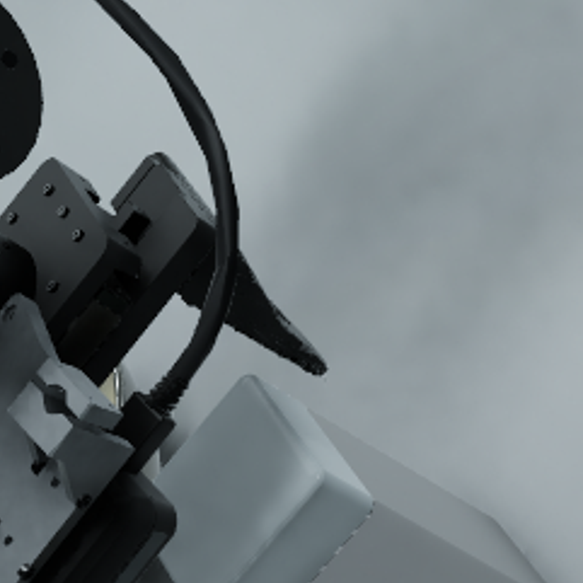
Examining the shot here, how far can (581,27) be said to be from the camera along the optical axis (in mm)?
918

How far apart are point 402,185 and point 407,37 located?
7.1 centimetres

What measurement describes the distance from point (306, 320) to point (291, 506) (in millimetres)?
234

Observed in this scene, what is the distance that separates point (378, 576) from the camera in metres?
0.753

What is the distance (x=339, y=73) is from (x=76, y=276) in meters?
0.345

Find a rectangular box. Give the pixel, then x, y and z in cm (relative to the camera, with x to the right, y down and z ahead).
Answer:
(240,528), at (-1.5, 7.1, 73.6)

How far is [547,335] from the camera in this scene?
0.862 metres

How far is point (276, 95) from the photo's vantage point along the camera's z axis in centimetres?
102.7

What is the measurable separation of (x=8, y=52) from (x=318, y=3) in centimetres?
43.4

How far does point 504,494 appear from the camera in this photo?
0.844m

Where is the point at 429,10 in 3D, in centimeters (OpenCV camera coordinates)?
(5.5, -11.3, 98.3)

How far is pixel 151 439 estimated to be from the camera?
648 millimetres

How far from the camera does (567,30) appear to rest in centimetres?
92.3

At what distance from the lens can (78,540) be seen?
64.3 centimetres

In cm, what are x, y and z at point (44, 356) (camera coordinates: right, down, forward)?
(-6.5, 1.7, 65.4)
